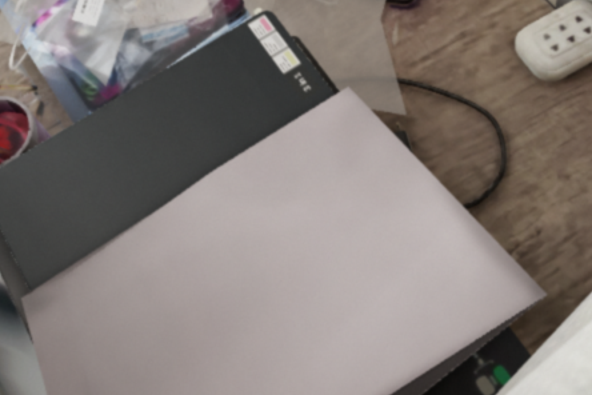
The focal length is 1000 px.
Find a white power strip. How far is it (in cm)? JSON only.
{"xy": [579, 20], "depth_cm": 102.7}
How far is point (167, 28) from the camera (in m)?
1.10
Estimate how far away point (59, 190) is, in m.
0.88
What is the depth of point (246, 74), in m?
0.90
